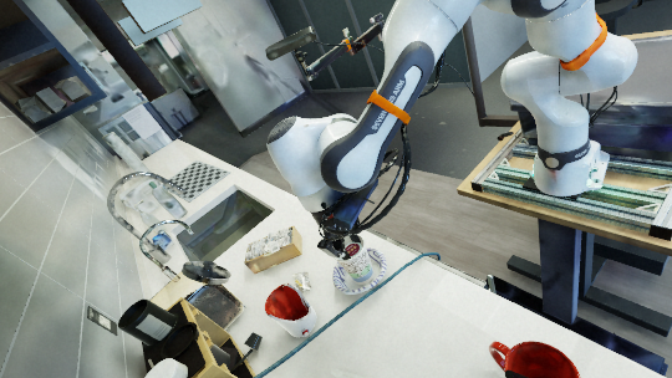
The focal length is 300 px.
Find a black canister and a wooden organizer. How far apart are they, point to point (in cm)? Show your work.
Black canister: pixel (159, 322), depth ≈ 61.9 cm
Wooden organizer: pixel (203, 372), depth ≈ 52.5 cm
Gap in the image plane ≈ 14.4 cm
Depth gap = 61.9 − 52.5 = 9.4 cm
Total distance = √(gap in the image plane² + depth gap²) = √(14.4² + 9.4²) = 17.2 cm
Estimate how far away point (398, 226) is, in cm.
216.6
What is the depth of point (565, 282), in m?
1.08
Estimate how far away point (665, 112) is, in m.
0.76
